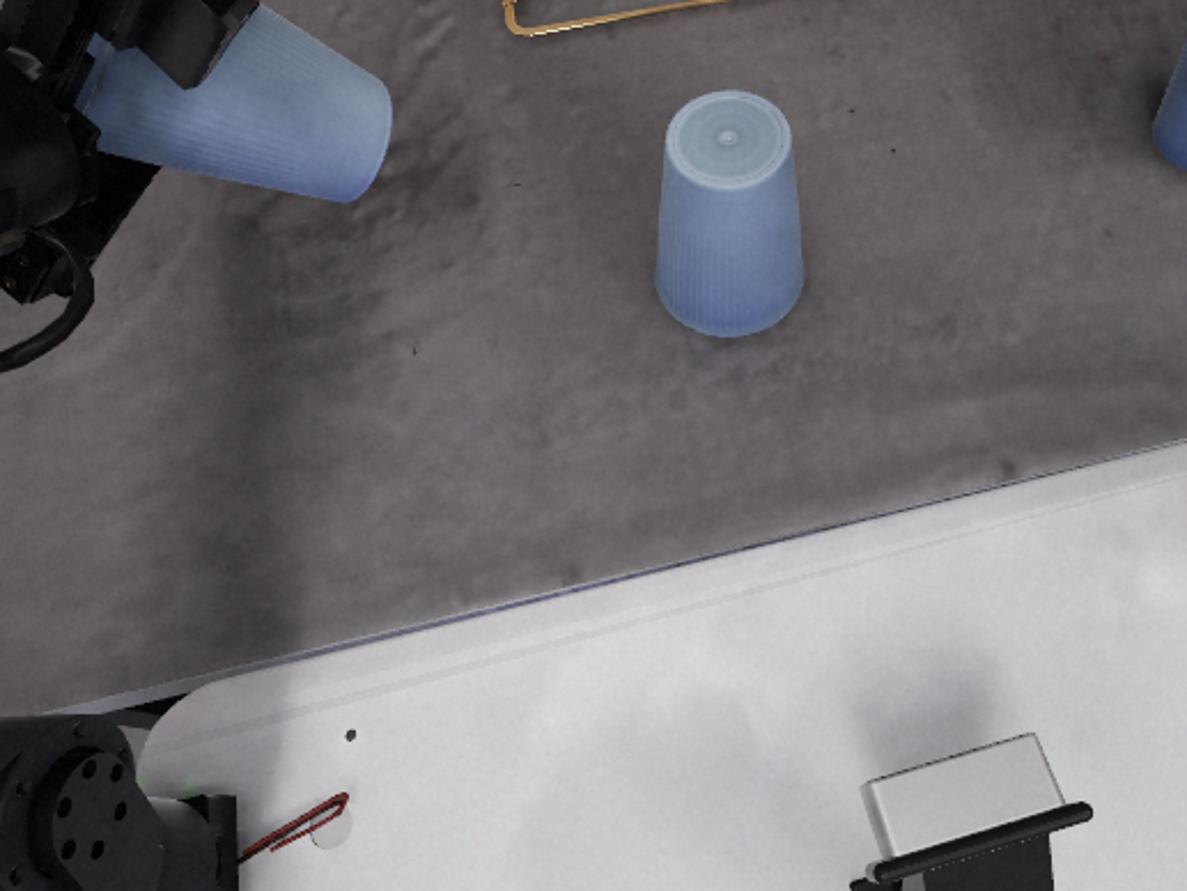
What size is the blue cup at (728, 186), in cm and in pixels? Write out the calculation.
Actual span ≈ 12.7 cm
Edge pixels: (728, 89), (728, 336)
Span in the image = 336 − 89 = 247 px
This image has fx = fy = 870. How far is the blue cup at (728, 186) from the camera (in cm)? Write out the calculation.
Depth = focal length × actual span / span in the image = 870 × 12.7 / 247 = 44.7 cm
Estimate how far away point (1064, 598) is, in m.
0.406
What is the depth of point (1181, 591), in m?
0.404
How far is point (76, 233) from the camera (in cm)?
32.4
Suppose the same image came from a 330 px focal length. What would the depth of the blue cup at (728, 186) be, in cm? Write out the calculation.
Depth = focal length × actual span / span in the image = 330 × 12.7 / 247 = 17.0 cm
